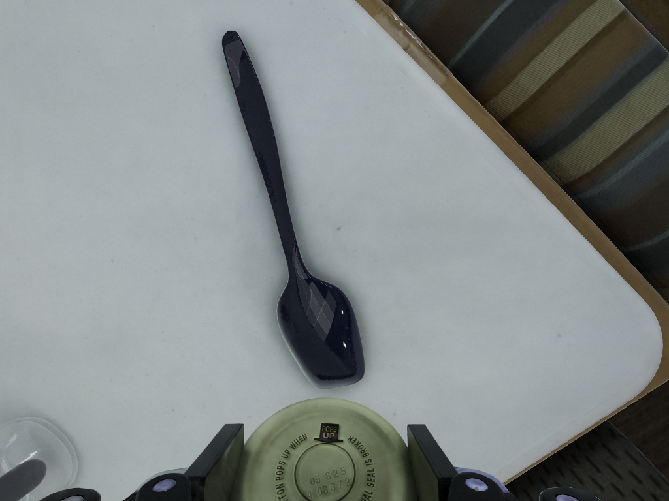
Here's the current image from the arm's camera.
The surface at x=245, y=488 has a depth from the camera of 4.1 inches.
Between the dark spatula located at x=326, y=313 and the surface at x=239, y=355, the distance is 3.4 inches.
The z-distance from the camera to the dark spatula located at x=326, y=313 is 7.6 inches.
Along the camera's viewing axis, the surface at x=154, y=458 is 10.1 inches out.
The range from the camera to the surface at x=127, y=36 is 8.7 inches.
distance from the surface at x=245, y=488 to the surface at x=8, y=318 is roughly 11.7 inches
